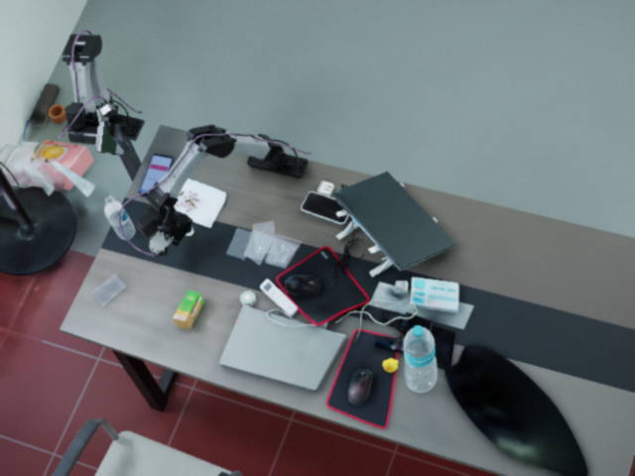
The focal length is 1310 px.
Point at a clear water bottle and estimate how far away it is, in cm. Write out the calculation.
Pixel: (424, 357)
Edges: (403, 360), (436, 359)
Apparent size = √((436 − 403)² + (360 − 359)²) = 33 px
Actual size ≈ 9.5 cm
Distance from the camera = focal length × actual size / apparent size = 1310 × 9.5 / 33 = 377.1 cm
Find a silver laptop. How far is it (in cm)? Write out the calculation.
Pixel: (271, 351)
Edges: (230, 334), (331, 364)
Apparent size = √((331 − 230)² + (364 − 334)²) = 105 px
Actual size ≈ 33.5 cm
Distance from the camera = focal length × actual size / apparent size = 1310 × 33.5 / 105 = 418.0 cm
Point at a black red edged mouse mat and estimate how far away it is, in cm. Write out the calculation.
Pixel: (345, 295)
Edges: (297, 307), (348, 270)
Apparent size = √((348 − 297)² + (307 − 270)²) = 63 px
Actual size ≈ 20.1 cm
Distance from the camera = focal length × actual size / apparent size = 1310 × 20.1 / 63 = 418.0 cm
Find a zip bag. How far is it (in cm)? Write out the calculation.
Pixel: (114, 283)
Edges: (97, 299), (121, 279)
Apparent size = √((121 − 97)² + (299 − 279)²) = 31 px
Actual size ≈ 9.8 cm
Distance from the camera = focal length × actual size / apparent size = 1310 × 9.8 / 31 = 414.1 cm
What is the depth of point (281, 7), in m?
5.672
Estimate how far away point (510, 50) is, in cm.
538.9
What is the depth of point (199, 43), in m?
5.641
